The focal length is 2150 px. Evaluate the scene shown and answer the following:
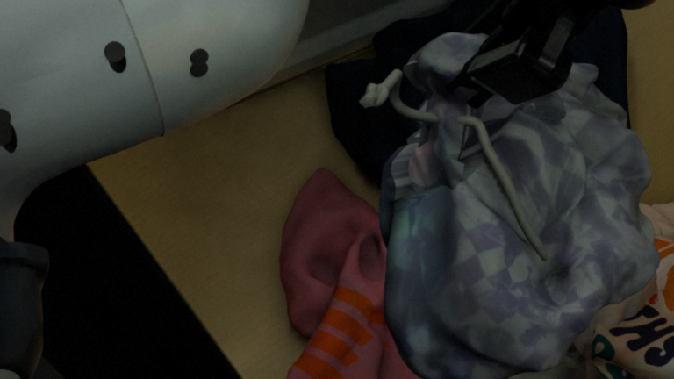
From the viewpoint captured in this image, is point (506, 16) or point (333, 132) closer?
point (506, 16)

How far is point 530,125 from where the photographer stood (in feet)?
3.844

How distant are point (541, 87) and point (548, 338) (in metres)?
0.169

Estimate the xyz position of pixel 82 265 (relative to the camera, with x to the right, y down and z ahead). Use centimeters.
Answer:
(-28.6, 8.5, 241.3)

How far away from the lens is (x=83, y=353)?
93.22 inches

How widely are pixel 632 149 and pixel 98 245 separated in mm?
1289

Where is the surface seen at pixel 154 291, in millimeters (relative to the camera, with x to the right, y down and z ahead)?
(-204, 114, 2396)

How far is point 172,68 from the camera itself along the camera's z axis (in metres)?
0.836

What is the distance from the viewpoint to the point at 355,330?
150.8 centimetres

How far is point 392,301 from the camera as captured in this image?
1208 mm

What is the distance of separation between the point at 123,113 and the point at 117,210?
799mm

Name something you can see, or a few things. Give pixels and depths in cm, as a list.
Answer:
- white cord (498,165): 116.4 cm

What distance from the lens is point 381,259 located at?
1.567 m

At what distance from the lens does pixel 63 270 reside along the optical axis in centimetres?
241.2

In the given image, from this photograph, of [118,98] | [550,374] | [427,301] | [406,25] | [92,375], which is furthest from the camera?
[92,375]

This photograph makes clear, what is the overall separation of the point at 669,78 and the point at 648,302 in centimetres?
26.3

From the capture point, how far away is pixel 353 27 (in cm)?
164.0

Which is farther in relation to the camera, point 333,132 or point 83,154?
point 333,132
